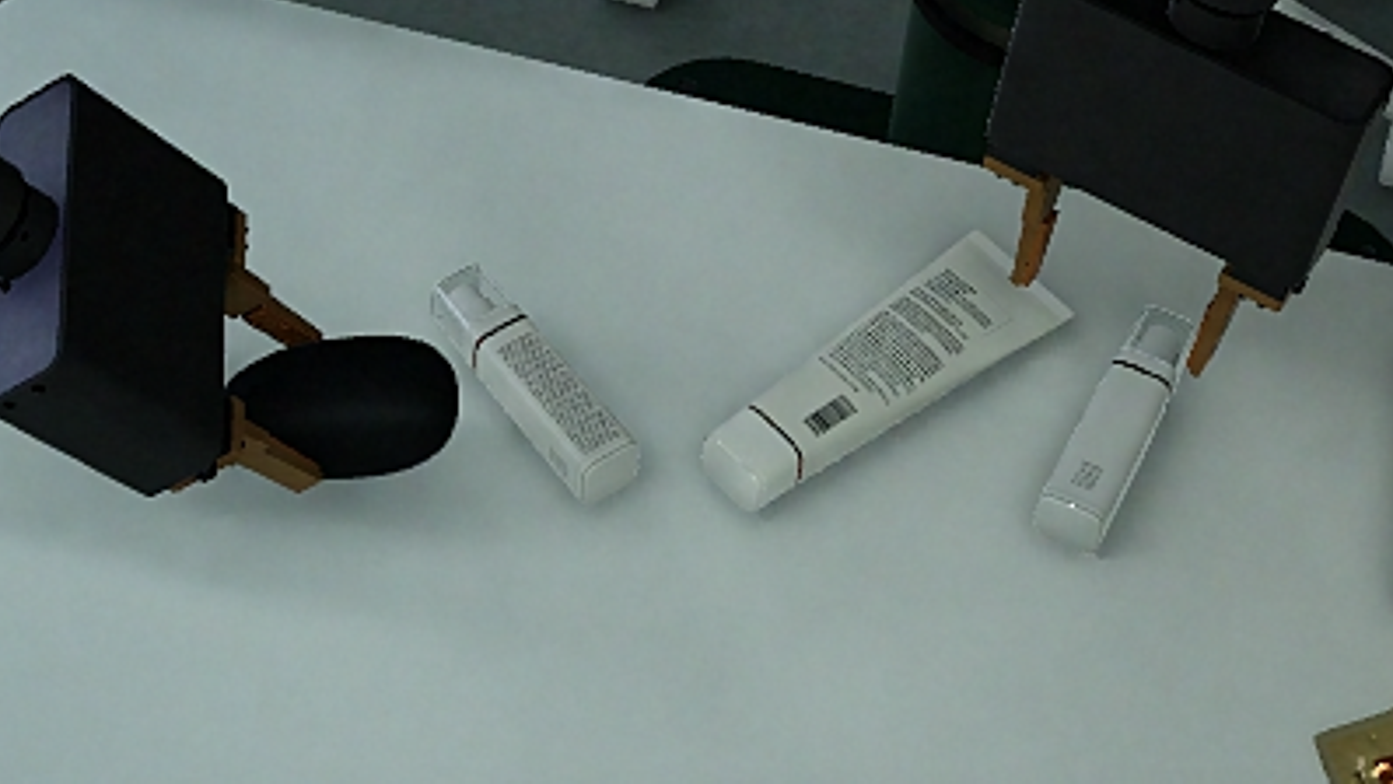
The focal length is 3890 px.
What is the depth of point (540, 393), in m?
1.653
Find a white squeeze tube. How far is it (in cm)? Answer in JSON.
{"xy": [876, 372], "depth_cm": 167.0}
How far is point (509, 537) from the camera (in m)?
1.641
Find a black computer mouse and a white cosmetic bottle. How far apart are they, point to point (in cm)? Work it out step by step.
Black computer mouse: pixel (309, 390), depth ≈ 155.9 cm
White cosmetic bottle: pixel (512, 351), depth ≈ 166.7 cm
Gap in the image plane ≈ 8.0 cm
Depth gap = 166.7 − 155.9 = 10.8 cm
Straight-line distance = √(gap in the image plane² + depth gap²) = √(8.0² + 10.8²) = 13.4 cm
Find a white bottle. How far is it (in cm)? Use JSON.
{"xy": [1142, 393], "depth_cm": 166.8}
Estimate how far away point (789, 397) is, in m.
1.657
